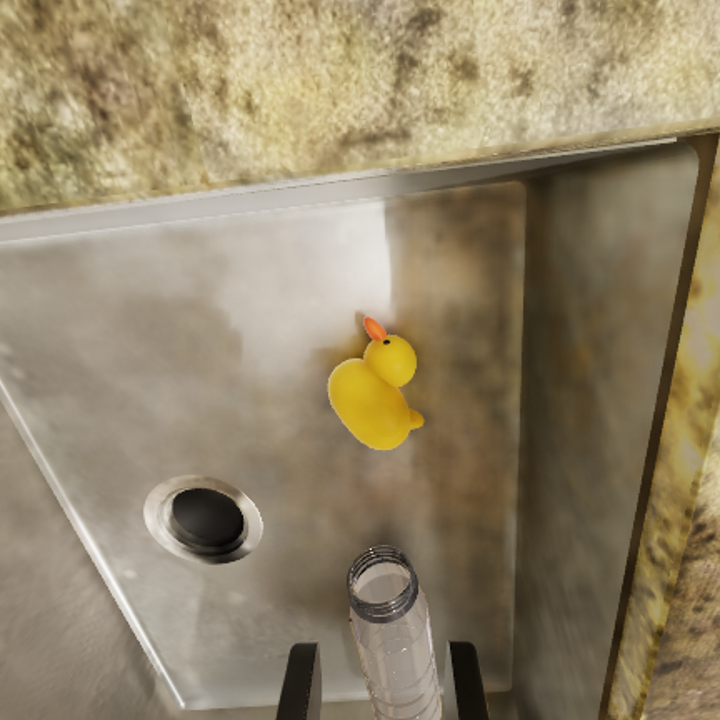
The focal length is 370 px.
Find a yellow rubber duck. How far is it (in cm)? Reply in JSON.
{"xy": [354, 389], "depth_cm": 22.9}
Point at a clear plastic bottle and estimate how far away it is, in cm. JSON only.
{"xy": [394, 589], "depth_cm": 36.0}
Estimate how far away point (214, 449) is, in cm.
30.2
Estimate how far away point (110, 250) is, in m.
0.241
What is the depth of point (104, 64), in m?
0.076
